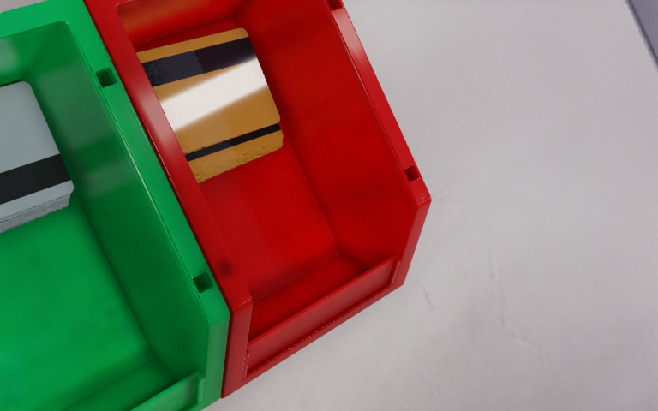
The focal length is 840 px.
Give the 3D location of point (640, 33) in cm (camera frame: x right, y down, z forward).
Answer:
(25.1, -13.9, 67.4)

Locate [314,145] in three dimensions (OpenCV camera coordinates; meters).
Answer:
(-0.007, -0.031, 0.441)

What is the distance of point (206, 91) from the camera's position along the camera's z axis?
42.5 cm

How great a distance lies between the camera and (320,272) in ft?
1.469

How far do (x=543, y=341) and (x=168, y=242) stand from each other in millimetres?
296

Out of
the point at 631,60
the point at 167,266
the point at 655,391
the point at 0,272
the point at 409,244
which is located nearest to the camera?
the point at 167,266

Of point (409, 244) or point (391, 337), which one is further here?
point (391, 337)

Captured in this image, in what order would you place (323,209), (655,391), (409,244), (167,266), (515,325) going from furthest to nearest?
(655,391), (515,325), (323,209), (409,244), (167,266)

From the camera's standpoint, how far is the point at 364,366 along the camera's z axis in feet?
1.510

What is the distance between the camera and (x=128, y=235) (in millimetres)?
359

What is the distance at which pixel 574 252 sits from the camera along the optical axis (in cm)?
56.6

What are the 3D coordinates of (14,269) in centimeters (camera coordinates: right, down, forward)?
(-13.9, 2.8, 36.9)

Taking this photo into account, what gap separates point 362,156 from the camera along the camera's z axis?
1.362 feet

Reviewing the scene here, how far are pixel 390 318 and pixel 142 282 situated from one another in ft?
0.529

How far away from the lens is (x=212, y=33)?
444 millimetres

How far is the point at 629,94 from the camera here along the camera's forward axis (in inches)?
24.77

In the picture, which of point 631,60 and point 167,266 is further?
point 631,60

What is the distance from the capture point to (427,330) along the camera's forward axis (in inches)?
19.20

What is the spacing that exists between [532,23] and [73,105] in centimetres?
35.4

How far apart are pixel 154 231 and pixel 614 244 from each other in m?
0.371

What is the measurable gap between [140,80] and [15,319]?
0.121m
